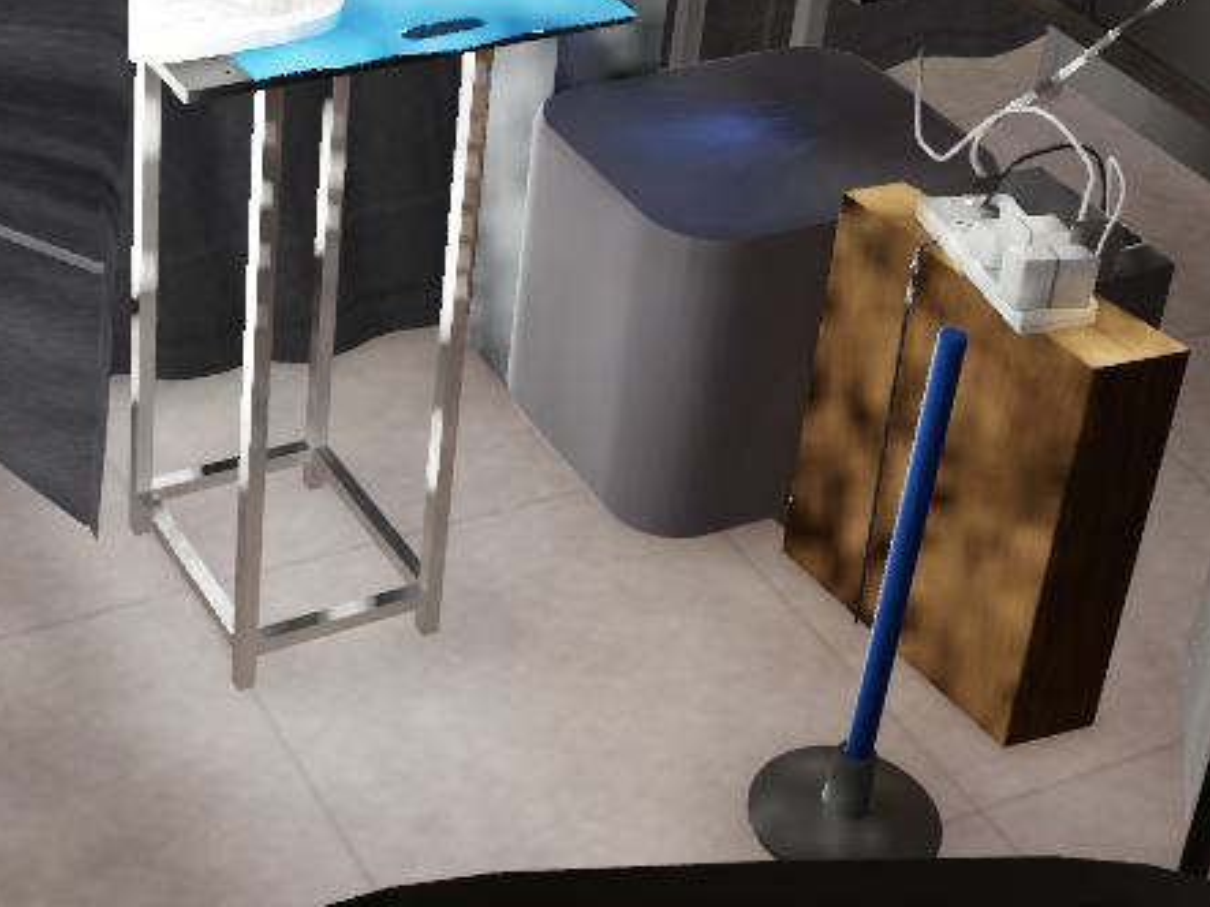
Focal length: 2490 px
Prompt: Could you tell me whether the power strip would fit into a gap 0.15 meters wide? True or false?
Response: True

